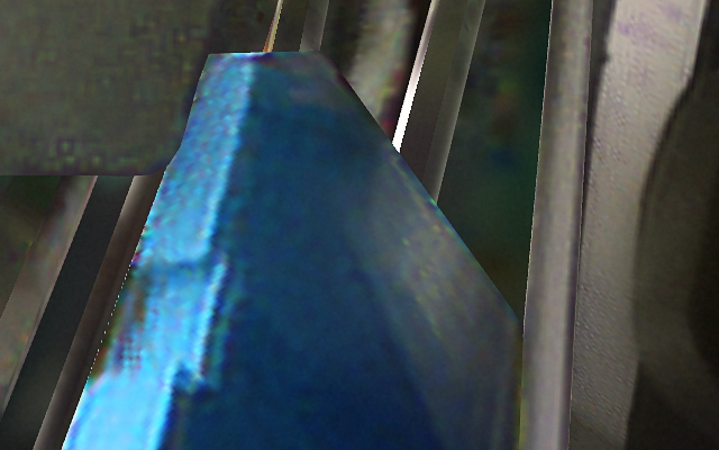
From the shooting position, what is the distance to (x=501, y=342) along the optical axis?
33.5 cm

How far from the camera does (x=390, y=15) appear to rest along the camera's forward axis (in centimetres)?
56.9

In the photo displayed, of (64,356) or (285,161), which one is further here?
(64,356)

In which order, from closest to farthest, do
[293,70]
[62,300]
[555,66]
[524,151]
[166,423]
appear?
1. [166,423]
2. [293,70]
3. [555,66]
4. [62,300]
5. [524,151]

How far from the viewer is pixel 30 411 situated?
438 mm

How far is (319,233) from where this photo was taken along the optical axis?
333 millimetres

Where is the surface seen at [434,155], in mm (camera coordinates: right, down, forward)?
(25, -23, 449)

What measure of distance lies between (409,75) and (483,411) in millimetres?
242

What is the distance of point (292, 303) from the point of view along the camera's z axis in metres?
0.322

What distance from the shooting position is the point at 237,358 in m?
0.311

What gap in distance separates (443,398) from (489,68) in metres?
0.247

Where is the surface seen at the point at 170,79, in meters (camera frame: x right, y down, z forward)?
(-0.043, -0.033, 0.302)

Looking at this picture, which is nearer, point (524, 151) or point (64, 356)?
point (64, 356)

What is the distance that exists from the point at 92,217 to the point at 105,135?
8.29 inches

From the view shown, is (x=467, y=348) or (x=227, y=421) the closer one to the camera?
(x=227, y=421)

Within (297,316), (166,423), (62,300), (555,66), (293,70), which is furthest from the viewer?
(62,300)

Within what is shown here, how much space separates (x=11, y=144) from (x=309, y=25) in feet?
0.725

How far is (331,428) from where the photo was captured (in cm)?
30.9

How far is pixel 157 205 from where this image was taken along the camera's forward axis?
1.074 ft

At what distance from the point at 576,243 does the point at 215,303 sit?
11.8 cm

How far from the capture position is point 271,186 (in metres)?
0.336

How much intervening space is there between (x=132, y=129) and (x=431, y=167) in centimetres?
17.0

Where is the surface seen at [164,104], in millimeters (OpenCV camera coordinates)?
(-44, -27, 299)
